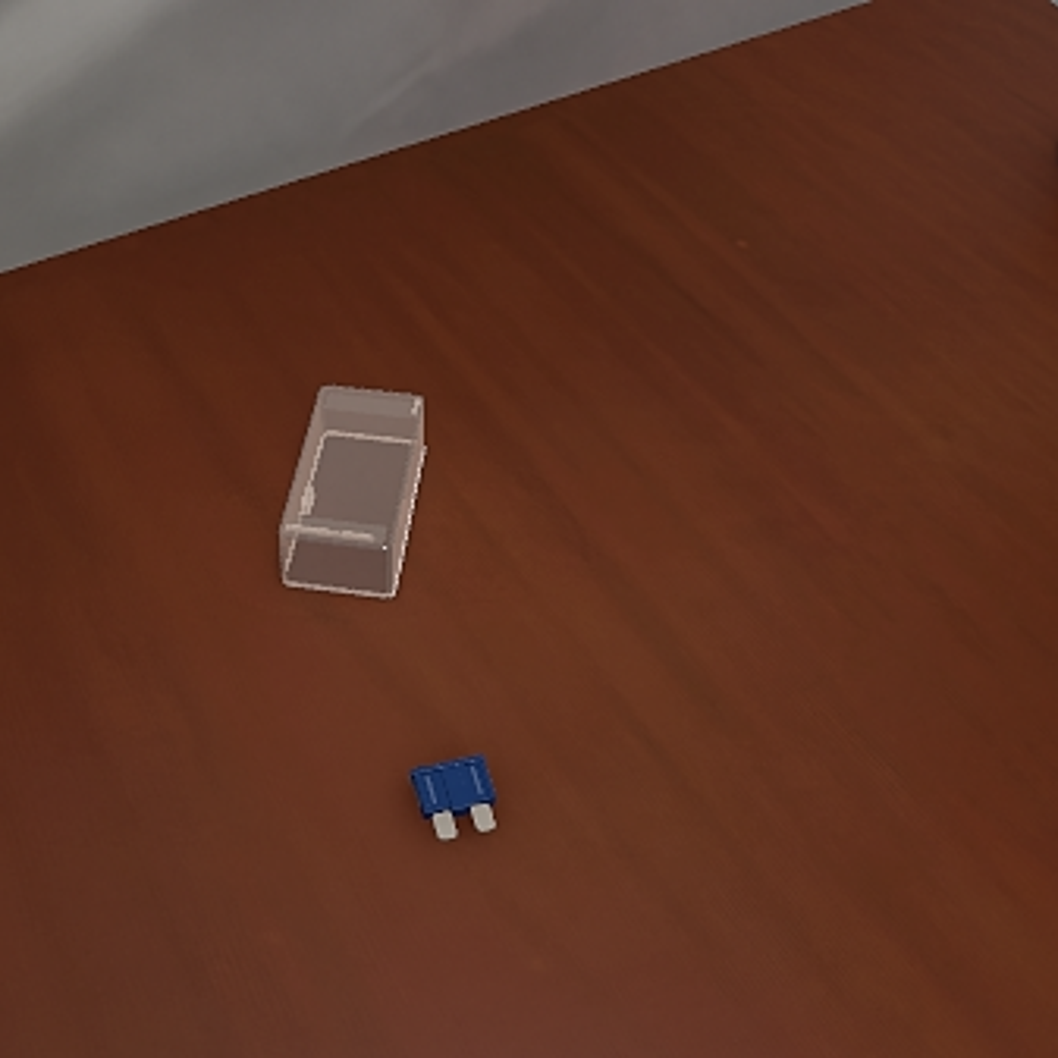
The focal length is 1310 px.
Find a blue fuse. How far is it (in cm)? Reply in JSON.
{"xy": [441, 780], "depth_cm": 32.3}
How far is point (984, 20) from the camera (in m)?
0.568
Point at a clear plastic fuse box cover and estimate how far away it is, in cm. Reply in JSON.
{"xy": [365, 500], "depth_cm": 36.0}
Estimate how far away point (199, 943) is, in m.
0.301
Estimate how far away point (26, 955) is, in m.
0.299
